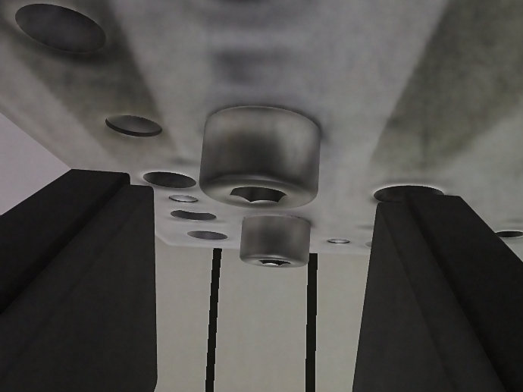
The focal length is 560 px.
**Determine whether the spot at pixel (139, 148) is within 3.8 cm of the end-effector fingertips. (yes/no)**
Yes.

**How much should the hand move in the plane perpendicular to the gripper's axis to point right at the spot at pixel (423, 160)? Roughly is fine.**
2 cm to the right, then 1 cm up.

**Is the spot at pixel (449, 182) positioned less than 2 cm from the arm's fingertips? (yes/no)**
No.

**depth from camera for the spot at pixel (423, 160)
Roughly is fine.**
About 7 cm.

